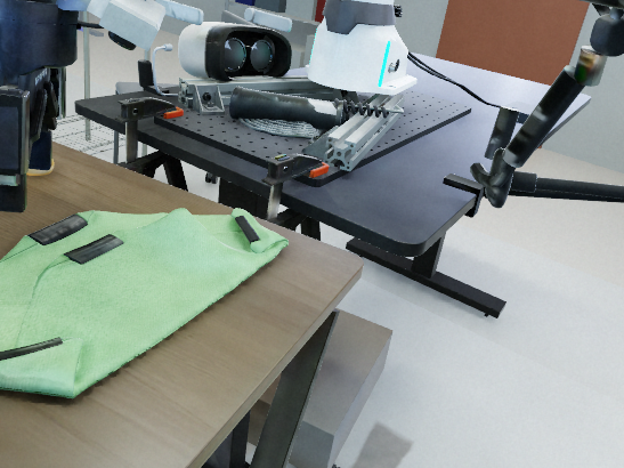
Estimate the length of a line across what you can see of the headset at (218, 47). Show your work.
Actual size ~ 9.1 cm
Endpoints: (209, 77), (226, 22)
Size in the image = sqrt((226 - 209)**2 + (77 - 22)**2) = 58 px
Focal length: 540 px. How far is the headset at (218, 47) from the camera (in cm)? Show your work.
Distance from the camera = focal length * actual size / size in the image = 540 * 9.1 / 58 = 84.7 cm
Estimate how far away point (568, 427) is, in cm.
137.2
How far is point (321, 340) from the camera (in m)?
0.494
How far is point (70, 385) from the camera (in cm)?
33.2
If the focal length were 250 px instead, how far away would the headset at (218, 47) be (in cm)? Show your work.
Distance from the camera = focal length * actual size / size in the image = 250 * 9.1 / 58 = 39.2 cm
